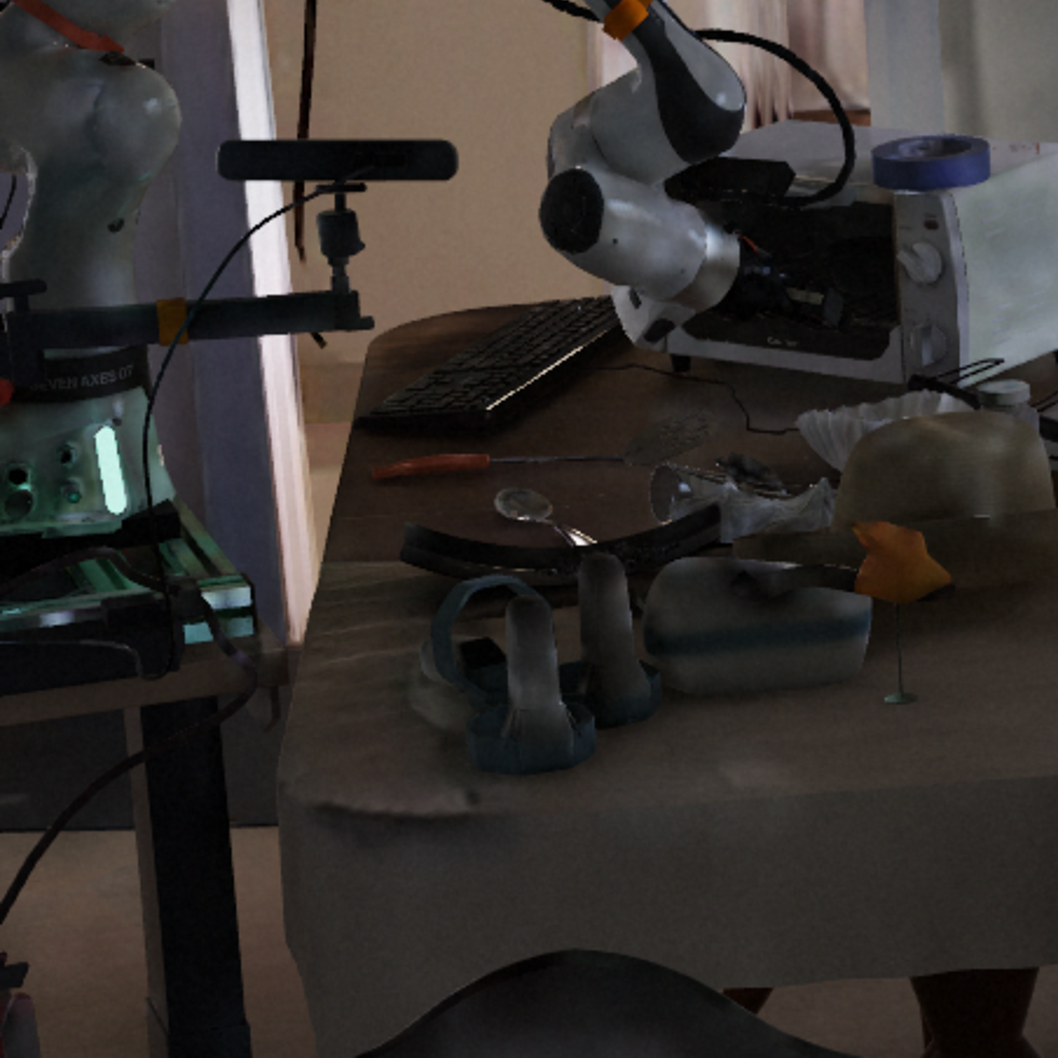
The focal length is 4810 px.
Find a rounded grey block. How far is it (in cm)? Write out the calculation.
Pixel: (708, 607)
Edges: (641, 626), (870, 626)
Span in the image = 870 - 641 = 229 px
True span ≈ 17.0 cm
Distance from the camera = focal length * true span / span in the image = 4810 * 17.0 / 229 = 357.1 cm
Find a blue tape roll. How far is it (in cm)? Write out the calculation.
Pixel: (953, 153)
Edges: (873, 167), (989, 158)
Span in the image = sqrt((989 - 873)^2 + (167 - 158)^2) = 116 px
True span ≈ 10.5 cm
Distance from the camera = focal length * true span / span in the image = 4810 * 10.5 / 116 = 435.4 cm
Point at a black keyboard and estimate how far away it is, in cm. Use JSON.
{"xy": [569, 333], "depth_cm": 461.7}
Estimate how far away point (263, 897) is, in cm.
539.8
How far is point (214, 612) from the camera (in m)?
3.736
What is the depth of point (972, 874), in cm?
337.3
